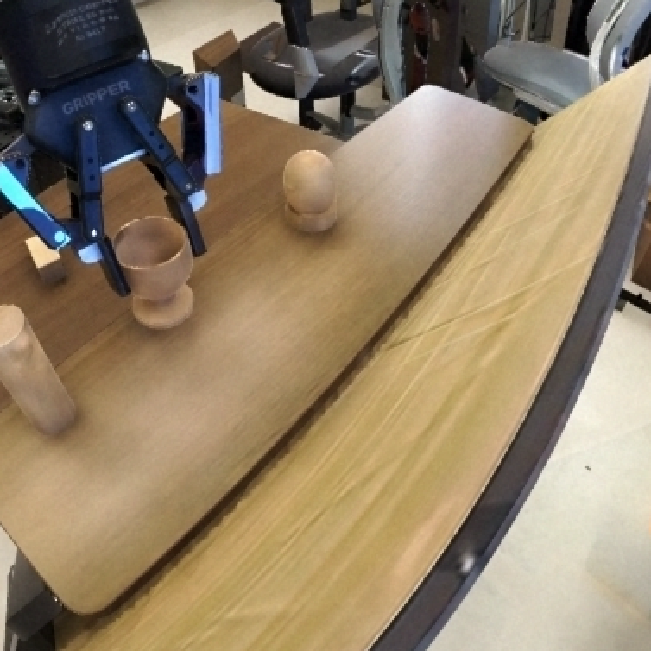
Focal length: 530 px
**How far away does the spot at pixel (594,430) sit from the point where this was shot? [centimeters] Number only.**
125.9

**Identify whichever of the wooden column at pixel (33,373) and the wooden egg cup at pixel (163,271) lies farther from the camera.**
wooden egg cup

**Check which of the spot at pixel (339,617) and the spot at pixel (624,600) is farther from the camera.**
spot at pixel (624,600)

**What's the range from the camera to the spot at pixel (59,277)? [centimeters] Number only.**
54.4

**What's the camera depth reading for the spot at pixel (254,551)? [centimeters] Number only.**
22.4

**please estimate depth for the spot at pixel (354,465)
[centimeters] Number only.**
24.1

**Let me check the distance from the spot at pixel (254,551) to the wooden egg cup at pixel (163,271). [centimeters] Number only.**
15.6

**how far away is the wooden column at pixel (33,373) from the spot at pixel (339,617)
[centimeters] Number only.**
19.3

